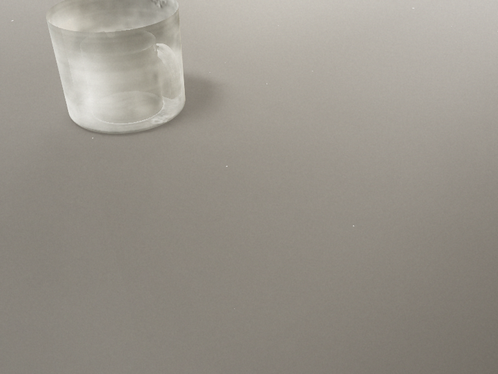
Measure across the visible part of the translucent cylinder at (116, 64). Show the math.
True size ~ 5.6 cm
Opposite edges: (58, 69), (182, 60)
Apparent size = sqrt((182 - 58)**2 + (69 - 60)**2) = 124 px
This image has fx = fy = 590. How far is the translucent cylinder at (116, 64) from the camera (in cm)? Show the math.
Depth = focal length * true size / apparent size = 590 * 5.6 / 124 = 26.6 cm
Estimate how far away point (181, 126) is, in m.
0.279
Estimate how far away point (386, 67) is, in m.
0.330
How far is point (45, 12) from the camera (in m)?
0.420
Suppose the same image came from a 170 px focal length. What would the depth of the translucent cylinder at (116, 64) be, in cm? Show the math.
Depth = focal length * true size / apparent size = 170 * 5.6 / 124 = 7.7 cm
